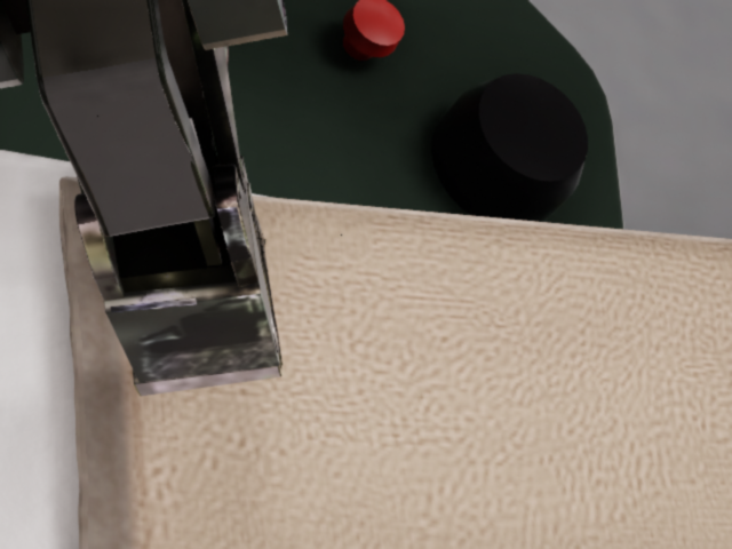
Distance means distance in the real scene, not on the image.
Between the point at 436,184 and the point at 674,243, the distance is 59.0 centimeters.
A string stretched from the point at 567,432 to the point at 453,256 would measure 4.5 centimeters.
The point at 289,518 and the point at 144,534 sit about 3.2 centimeters from each other.
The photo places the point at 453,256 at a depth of 56.3 centimeters.
